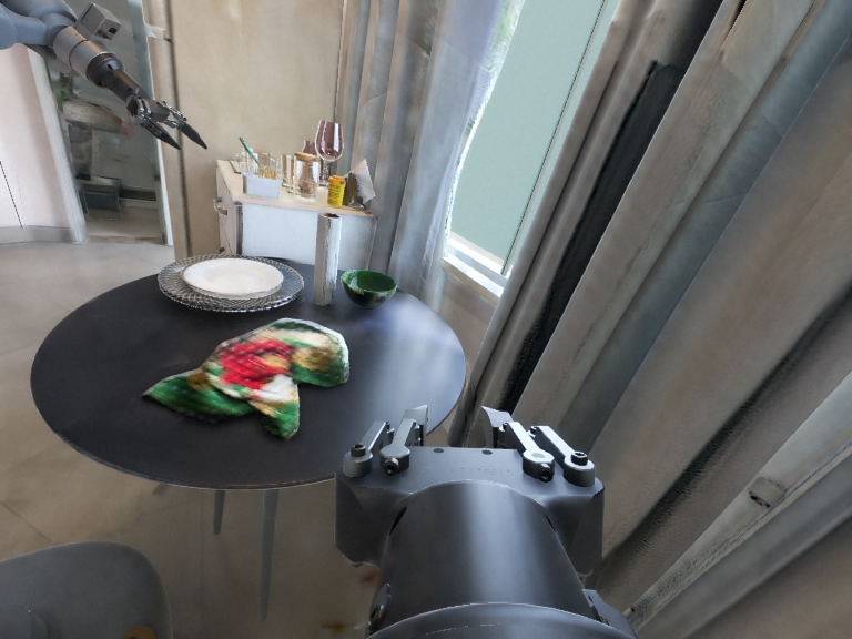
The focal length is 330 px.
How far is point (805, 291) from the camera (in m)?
0.282
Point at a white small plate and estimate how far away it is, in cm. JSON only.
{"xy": [208, 271], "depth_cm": 71.3}
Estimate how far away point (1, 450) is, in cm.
103.6
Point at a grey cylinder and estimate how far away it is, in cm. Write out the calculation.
Pixel: (322, 261)
Endpoints: (323, 305), (330, 213)
Span in the image = sqrt((330 - 323)^2 + (305 - 213)^2) = 92 px
Actual span: about 20.8 cm
Depth = focal length * actual span / span in the image = 330 * 20.8 / 92 = 74.6 cm
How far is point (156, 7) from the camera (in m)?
0.952
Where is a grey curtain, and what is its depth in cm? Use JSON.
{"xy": [433, 186], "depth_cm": 84.5}
